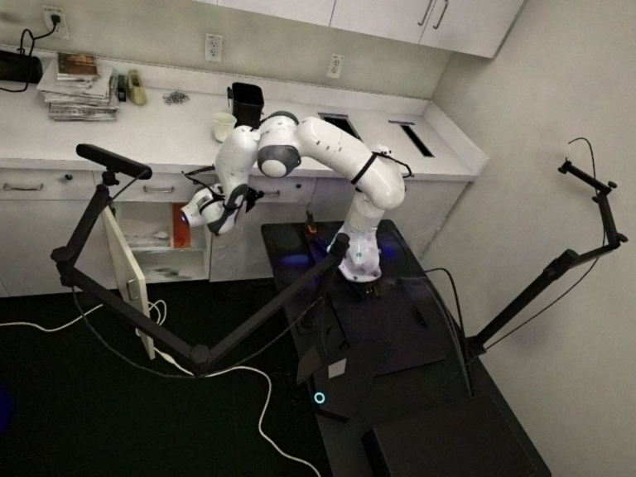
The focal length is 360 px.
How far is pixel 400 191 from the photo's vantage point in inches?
40.22

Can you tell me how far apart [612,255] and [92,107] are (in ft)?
6.53

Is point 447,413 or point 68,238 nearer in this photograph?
point 447,413

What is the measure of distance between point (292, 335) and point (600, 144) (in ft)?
4.24

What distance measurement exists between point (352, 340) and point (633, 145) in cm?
115.3

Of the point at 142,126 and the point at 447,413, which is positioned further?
the point at 142,126

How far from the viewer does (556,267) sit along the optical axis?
3.027 feet

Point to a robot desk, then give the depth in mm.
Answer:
(378, 378), 1057 mm

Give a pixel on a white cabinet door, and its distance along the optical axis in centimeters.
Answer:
(133,277), 125.5 centimeters

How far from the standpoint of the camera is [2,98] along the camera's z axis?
135.4 cm

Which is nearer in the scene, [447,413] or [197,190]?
[447,413]

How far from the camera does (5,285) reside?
5.090 ft

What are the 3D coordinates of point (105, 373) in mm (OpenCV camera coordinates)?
(-914, 583, 1571)

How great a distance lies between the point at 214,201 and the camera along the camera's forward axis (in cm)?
124.6

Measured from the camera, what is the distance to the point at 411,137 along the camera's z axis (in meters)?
2.04

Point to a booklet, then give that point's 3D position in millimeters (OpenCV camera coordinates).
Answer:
[79,67], at (-931, -669, 1427)

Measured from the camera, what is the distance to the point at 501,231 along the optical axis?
5.715ft

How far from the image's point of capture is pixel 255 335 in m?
1.77

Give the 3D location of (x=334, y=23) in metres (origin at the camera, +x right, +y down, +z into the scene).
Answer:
(0.063, -0.836, 1.419)

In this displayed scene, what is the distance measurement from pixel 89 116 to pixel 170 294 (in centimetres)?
92.9
